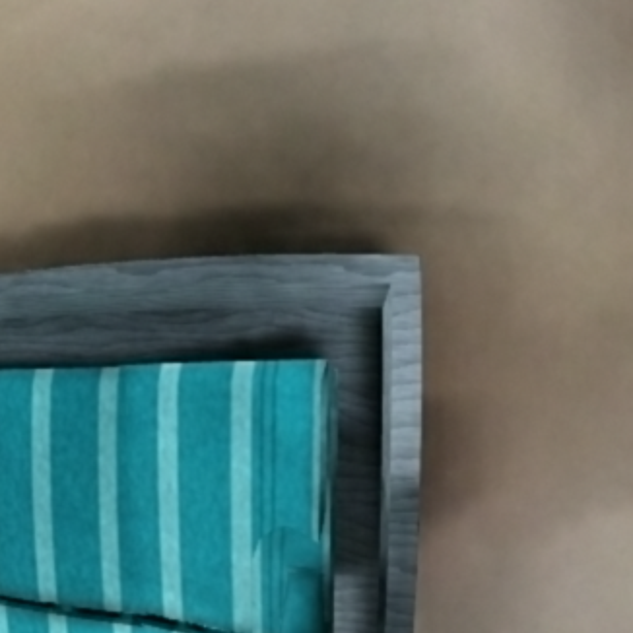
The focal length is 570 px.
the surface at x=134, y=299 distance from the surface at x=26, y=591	111 mm
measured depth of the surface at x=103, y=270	156 mm
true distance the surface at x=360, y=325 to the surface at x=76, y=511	114 mm
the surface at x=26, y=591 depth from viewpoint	166 mm
